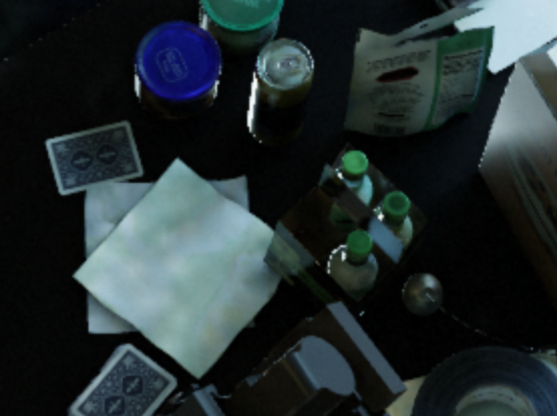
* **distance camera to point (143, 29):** 2.55 m
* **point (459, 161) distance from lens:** 2.52 m
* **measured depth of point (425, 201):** 2.50 m
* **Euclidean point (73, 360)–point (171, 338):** 0.10 m
